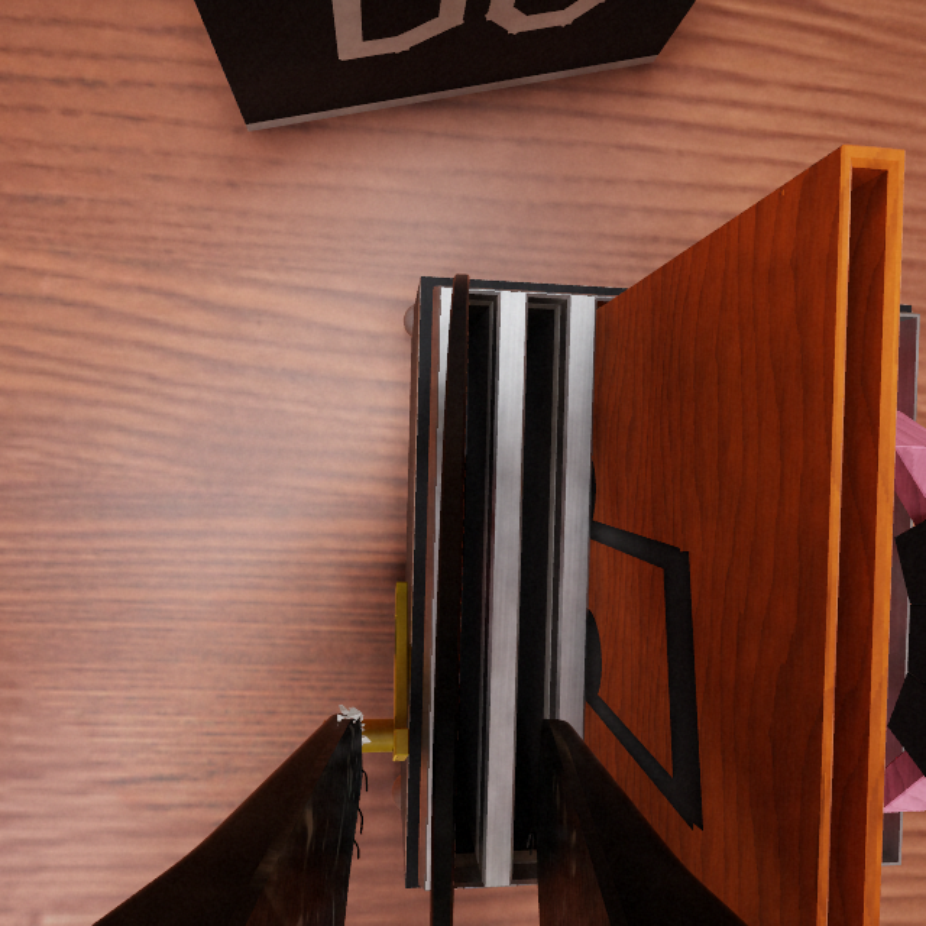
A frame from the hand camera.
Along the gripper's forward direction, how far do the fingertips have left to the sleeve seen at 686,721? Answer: 2.2 cm.
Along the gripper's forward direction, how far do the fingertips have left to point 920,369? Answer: 17.3 cm.
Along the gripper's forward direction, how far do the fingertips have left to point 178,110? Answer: 16.4 cm.
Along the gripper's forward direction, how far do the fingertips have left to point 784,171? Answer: 18.9 cm.
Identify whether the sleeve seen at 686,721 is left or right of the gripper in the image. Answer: Right.
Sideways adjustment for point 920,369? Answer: 16.7 cm right.
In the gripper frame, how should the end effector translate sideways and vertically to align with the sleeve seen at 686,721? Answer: 4.1 cm right; 1.3 cm down.
